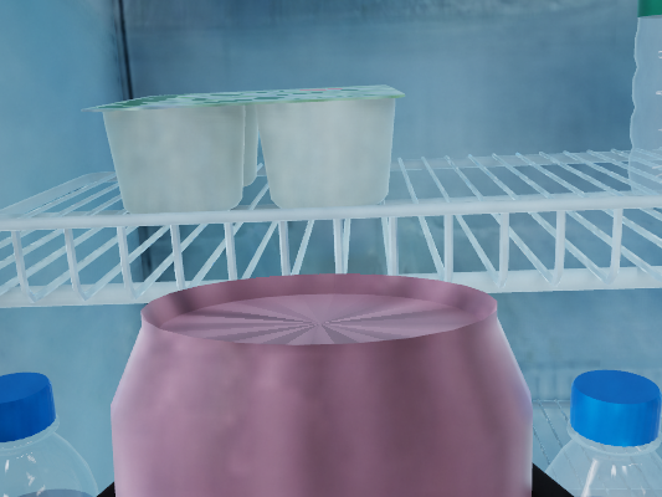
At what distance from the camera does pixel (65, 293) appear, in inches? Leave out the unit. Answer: 8.9
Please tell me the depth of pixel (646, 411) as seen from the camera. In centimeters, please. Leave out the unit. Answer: 25.0
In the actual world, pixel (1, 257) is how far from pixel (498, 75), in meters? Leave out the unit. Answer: 0.395
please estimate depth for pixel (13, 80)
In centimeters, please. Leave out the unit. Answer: 42.0
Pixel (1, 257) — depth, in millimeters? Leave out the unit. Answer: 401
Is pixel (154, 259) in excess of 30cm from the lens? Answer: yes
